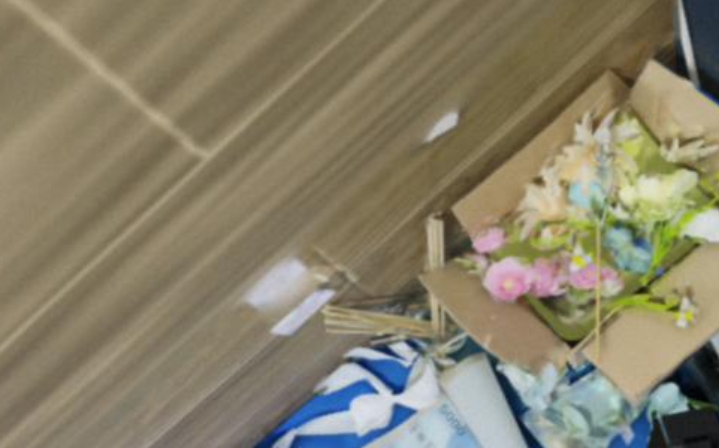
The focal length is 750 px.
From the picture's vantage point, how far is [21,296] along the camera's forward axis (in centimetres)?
47.3

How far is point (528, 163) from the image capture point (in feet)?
2.557

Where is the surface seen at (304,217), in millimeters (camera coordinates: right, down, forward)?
(-46, -5, 621)

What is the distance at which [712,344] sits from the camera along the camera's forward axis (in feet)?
2.445

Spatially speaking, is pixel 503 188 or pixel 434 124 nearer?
pixel 434 124

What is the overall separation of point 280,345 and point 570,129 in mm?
370

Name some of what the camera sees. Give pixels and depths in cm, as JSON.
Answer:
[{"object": "white ribbon", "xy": [360, 408], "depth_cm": 90.0}, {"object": "artificial flower sprig", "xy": [627, 303], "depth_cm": 74.7}, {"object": "small blue green artificial flower", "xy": [640, 253], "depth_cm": 75.6}]

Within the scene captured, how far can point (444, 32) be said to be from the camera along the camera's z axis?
56.2 centimetres

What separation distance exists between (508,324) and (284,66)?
396 millimetres

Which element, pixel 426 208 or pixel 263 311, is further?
pixel 426 208

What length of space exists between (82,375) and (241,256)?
0.158m

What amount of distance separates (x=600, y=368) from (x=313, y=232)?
31.4cm

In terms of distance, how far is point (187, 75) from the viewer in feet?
1.420

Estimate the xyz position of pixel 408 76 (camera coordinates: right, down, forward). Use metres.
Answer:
(0.037, -0.111, 0.573)

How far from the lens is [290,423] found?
3.029 ft

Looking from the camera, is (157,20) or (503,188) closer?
(157,20)

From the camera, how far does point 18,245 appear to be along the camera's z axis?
1.447 ft

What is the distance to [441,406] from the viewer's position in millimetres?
860
